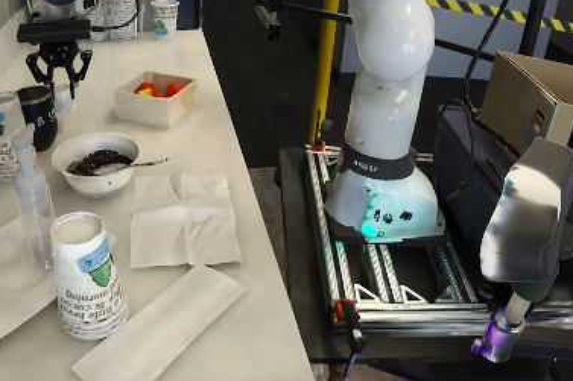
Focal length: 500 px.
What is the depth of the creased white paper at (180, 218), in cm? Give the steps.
Physical size ≈ 16.1 cm
Edges: (131, 221), (235, 216)
Apparent size = sqrt((235 - 131)^2 + (221 - 216)^2) = 104 px
Depth = focal length * physical size / apparent size = 500 * 16.1 / 104 = 77.4 cm
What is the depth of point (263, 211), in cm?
225.5
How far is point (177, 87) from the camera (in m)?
1.05
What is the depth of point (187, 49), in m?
1.45
